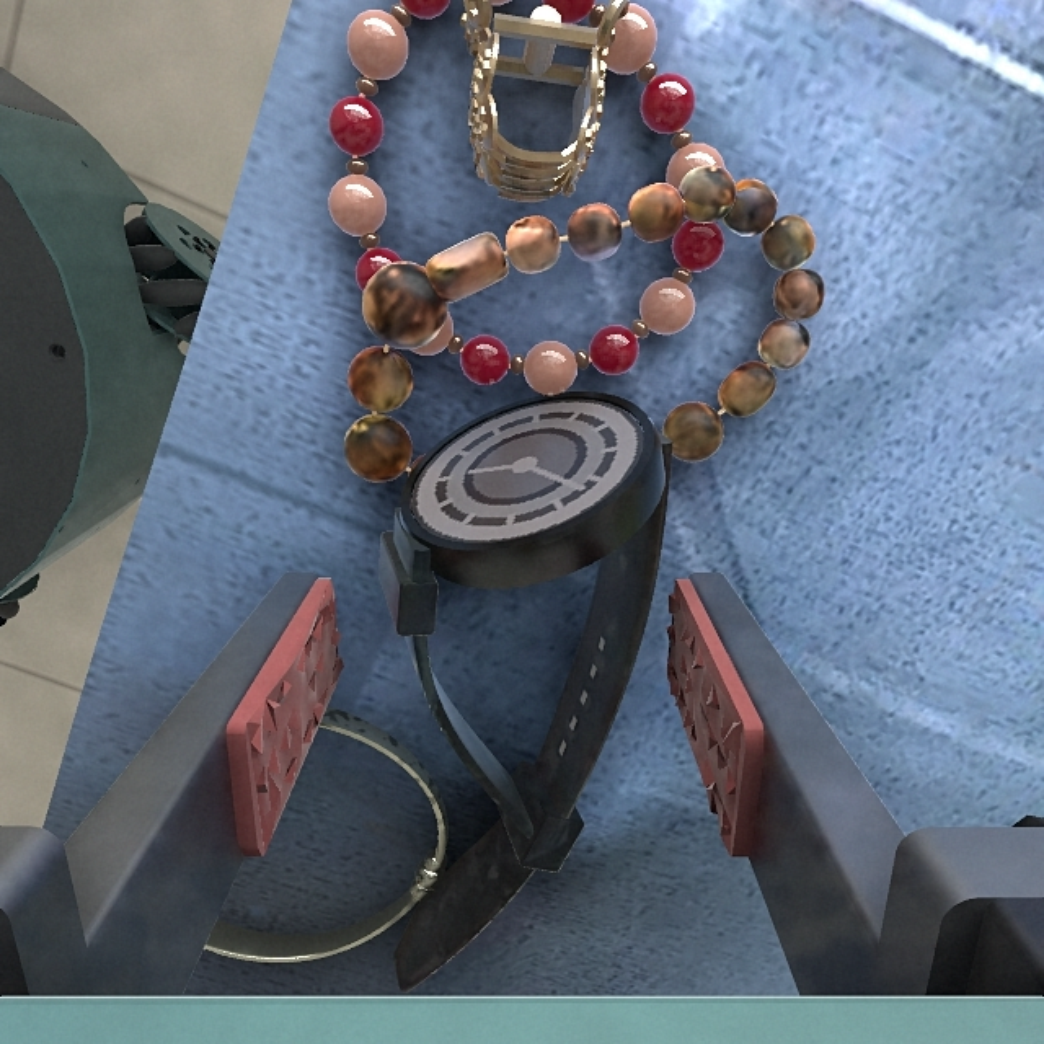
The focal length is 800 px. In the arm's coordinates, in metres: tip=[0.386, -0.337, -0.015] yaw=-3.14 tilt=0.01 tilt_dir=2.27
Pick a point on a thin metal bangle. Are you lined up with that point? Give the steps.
Thin metal bangle: at (273, 946)
Going straight down, the gripper lands at: (505, 580)
Offset right in the picture ≈ -0.047 m
Offset up in the picture ≈ -0.078 m
Picture right, in the arm's axes = (cos(yaw), sin(yaw)) = (cos(-3.14), sin(-3.14)) = (-1.000, -0.002)
Picture up, in the arm's axes = (-sin(yaw), cos(yaw)) = (0.002, -1.000)
Move = offset right * picture right + offset up * picture up = -0.047 * (-1.000, -0.002) + (-0.078) * (0.002, -1.000) = (0.047, 0.078) m
Target = tip + move = (0.386, -0.337) + (0.047, 0.078) = (0.433, -0.259) m
Distance to move = sqrt(0.047^2 + 0.078^2) = 0.091 m
Lined up (within 0.02 m)? 0.091 >= 0.02, so no
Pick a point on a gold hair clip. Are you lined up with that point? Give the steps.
Gold hair clip: at (495, 165)
Going straight down, the gripper lands at: (505, 580)
Offset right in the picture ≈ -0.002 m
Offset up in the picture ≈ 0.065 m
Picture right, in the arm's axes = (cos(yaw), sin(yaw)) = (cos(-3.14), sin(-3.14)) = (-1.000, -0.002)
Picture up, in the arm's axes = (-sin(yaw), cos(yaw)) = (0.002, -1.000)
Move = offset right * picture right + offset up * picture up = -0.002 * (-1.000, -0.002) + 0.065 * (0.002, -1.000) = (0.002, -0.065) m
Target = tip + move = (0.386, -0.337) + (0.002, -0.065) = (0.388, -0.402) m
Distance to move = sqrt(0.002^2 + (-0.065)^2) = 0.065 m
Lined up (within 0.02 m)? 0.065 >= 0.02, so no
